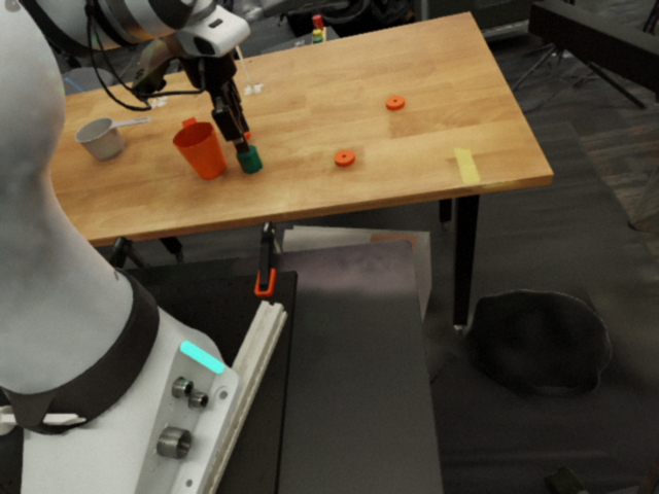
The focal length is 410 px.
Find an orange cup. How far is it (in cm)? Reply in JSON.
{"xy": [203, 156], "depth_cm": 72.3}
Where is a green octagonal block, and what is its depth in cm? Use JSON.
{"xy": [253, 166], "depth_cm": 74.5}
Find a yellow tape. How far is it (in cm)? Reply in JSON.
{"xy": [470, 180], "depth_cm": 63.0}
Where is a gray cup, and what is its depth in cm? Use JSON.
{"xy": [102, 147], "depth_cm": 86.8}
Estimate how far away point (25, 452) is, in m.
0.324
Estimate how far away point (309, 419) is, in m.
0.420
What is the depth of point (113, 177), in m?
0.849
